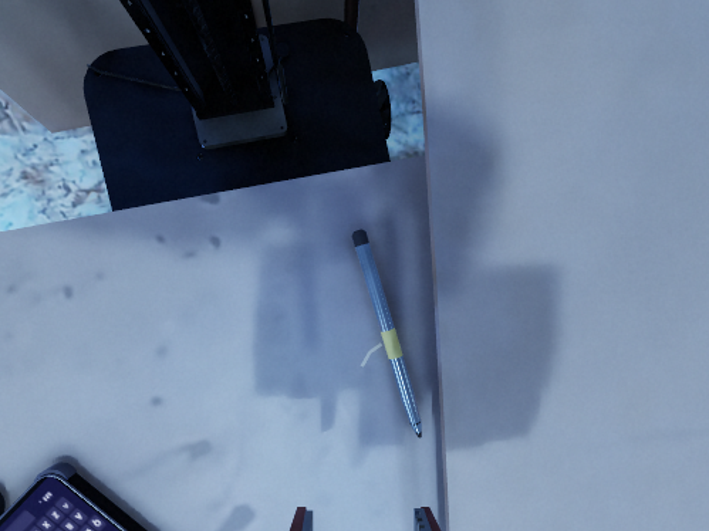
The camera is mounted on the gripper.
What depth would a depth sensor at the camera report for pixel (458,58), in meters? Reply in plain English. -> Approximately 0.165 meters.
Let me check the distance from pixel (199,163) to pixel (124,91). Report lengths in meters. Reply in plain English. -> Roughly 0.191 meters in a straight line.
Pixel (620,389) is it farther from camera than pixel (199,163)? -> no
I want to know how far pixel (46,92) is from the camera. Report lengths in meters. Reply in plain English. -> It's roughly 0.824 meters from the lens.
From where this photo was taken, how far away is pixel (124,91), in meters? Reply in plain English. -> It's about 0.657 meters away.
